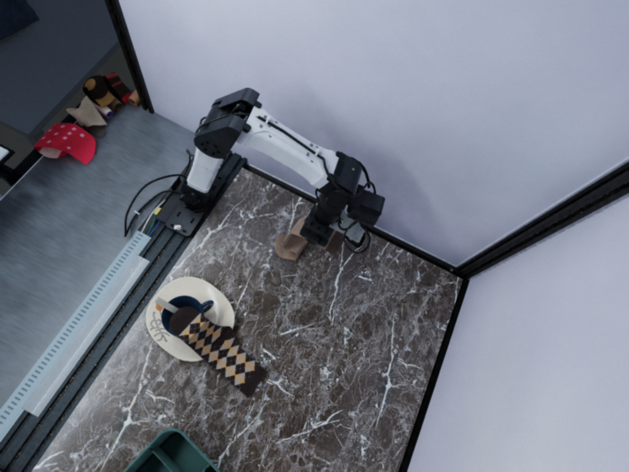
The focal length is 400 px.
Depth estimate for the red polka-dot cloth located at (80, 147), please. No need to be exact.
106 cm

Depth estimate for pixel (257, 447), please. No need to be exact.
89 cm

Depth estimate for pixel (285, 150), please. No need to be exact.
70 cm

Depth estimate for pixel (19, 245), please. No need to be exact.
96 cm

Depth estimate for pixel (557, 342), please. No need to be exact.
65 cm

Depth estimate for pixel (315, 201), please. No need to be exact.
118 cm

